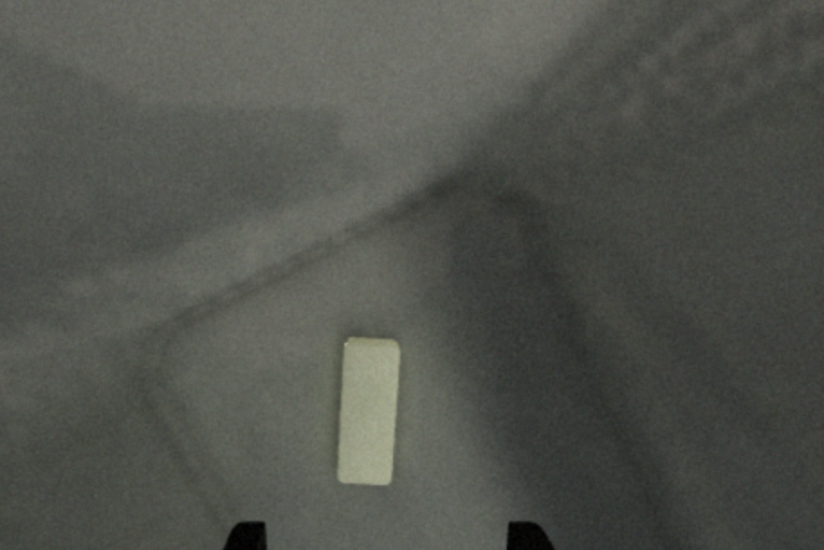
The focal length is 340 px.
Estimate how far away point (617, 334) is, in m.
0.16
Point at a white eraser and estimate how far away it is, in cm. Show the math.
Position in the image: (379, 359)
Edge pixels: (363, 482), (372, 339)
Span in pixels = √((372 - 363)² + (482 - 339)²) = 143 px
Actual span ≈ 7.9 cm
Depth = focal length · actual span / span in pixels = 340 · 7.9 / 143 = 18.8 cm
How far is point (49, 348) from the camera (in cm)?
11.9
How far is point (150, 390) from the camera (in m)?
0.19
